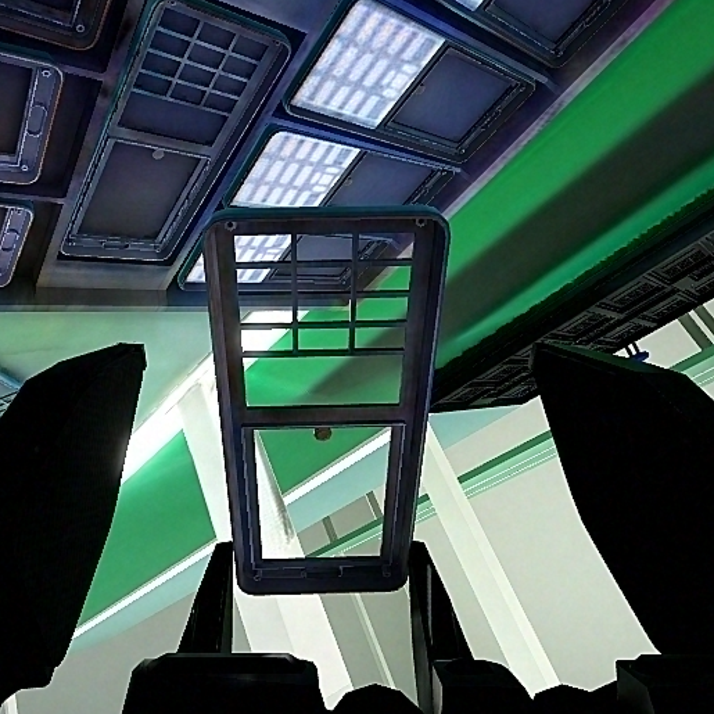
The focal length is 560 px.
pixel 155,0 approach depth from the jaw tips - 10.8 cm.
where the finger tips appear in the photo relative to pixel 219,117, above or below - Below.
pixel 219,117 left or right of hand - Left.
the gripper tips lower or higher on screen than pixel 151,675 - Higher.
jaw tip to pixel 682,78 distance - 37.5 cm.
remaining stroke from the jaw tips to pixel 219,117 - 15.1 cm.
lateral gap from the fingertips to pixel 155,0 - 5.4 cm left.
